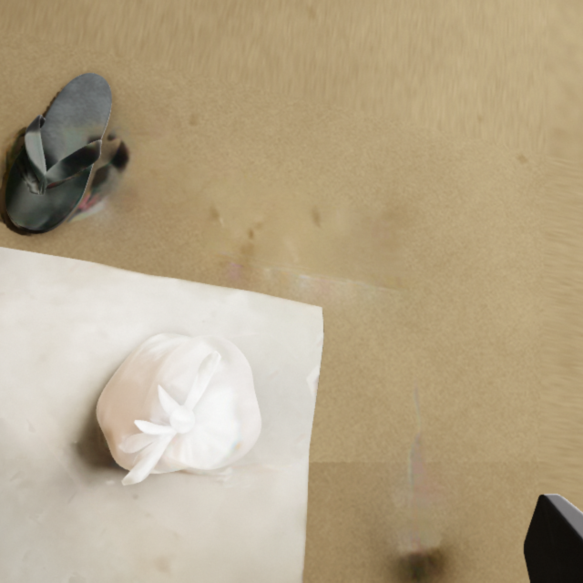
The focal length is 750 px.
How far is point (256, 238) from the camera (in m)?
1.161
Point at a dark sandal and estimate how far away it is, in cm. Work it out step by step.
Pixel: (41, 168)
Endpoints: (24, 137), (92, 166)
Size in the image = sqrt((92 - 24)^2 + (166 - 137)^2) = 74 px
Physical size: about 10.3 cm
Depth = focal length * physical size / size in the image = 750 * 10.3 / 74 = 104.4 cm
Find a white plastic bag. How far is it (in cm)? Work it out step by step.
Pixel: (181, 393)
Endpoints: (97, 419), (253, 388)
Size in the image = sqrt((253 - 97)^2 + (419 - 388)^2) = 159 px
Physical size: about 17.7 cm
Depth = focal length * physical size / size in the image = 750 * 17.7 / 159 = 83.5 cm
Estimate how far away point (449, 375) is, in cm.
117.0
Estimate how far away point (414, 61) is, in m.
1.300
